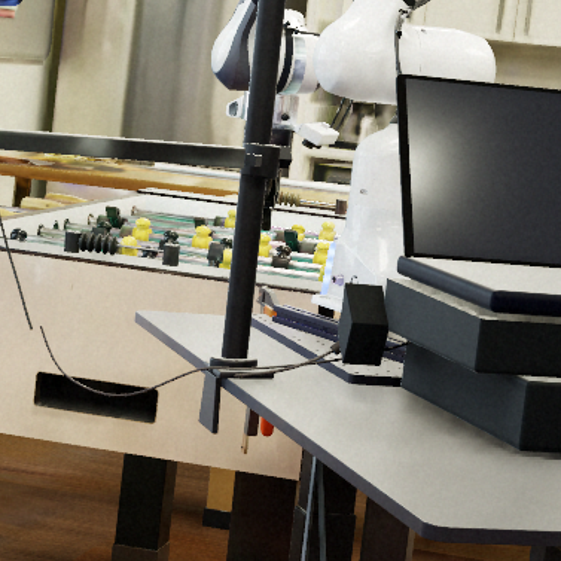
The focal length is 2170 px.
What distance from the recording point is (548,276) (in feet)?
8.358

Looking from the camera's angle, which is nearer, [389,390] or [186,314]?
[389,390]

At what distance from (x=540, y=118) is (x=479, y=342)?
46.8cm

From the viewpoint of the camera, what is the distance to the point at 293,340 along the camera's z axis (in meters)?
2.894

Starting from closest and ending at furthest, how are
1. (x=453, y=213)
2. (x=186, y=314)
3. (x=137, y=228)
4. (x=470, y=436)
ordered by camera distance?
(x=470, y=436), (x=453, y=213), (x=186, y=314), (x=137, y=228)

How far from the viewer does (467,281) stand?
2.411 meters

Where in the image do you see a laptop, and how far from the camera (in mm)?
(508, 189), 2657 mm

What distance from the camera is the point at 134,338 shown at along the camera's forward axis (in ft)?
11.186

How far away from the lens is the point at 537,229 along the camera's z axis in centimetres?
265.5

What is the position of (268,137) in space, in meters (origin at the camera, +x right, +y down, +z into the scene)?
(-0.014, -0.173, 2.627)

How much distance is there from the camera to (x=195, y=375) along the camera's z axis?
3.392 meters

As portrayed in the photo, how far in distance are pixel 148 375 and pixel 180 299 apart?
133 mm

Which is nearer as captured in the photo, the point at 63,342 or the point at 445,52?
the point at 445,52

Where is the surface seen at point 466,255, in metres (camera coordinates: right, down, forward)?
(0.223, -0.030, 2.614)

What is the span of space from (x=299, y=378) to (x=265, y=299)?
1.586 feet

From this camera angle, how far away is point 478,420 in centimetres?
244.0

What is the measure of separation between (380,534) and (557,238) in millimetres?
2131

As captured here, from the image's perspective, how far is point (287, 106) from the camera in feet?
11.236
